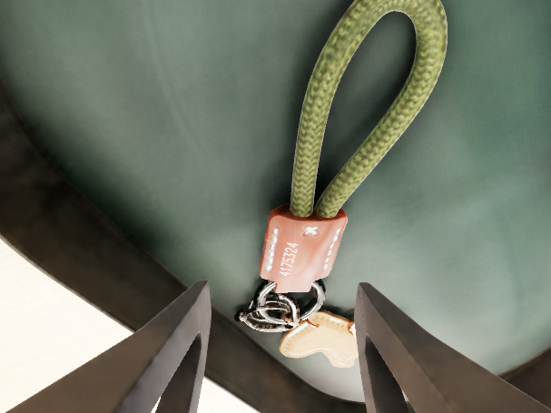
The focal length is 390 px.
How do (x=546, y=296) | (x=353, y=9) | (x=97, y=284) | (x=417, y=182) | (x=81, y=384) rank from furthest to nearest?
(x=546, y=296), (x=417, y=182), (x=97, y=284), (x=353, y=9), (x=81, y=384)

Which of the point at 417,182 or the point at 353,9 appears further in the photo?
the point at 417,182

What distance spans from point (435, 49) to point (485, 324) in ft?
0.488

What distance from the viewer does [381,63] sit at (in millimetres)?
103

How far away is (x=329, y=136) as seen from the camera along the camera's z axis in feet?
0.378

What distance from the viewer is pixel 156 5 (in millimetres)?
89

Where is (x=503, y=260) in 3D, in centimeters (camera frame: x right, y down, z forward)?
(9.4, 2.2, 16.0)

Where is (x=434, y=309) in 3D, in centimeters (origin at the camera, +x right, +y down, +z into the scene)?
(7.2, 4.7, 17.7)

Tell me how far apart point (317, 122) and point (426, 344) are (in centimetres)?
5.7

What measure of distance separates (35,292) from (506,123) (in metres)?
0.173

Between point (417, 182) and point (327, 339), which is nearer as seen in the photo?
point (417, 182)

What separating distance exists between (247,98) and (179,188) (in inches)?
1.42

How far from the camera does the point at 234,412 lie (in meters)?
0.221

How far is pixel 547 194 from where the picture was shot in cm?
14.0

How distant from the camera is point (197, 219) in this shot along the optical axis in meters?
0.128

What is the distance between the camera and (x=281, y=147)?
0.115 metres

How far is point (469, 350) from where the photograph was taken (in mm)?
203
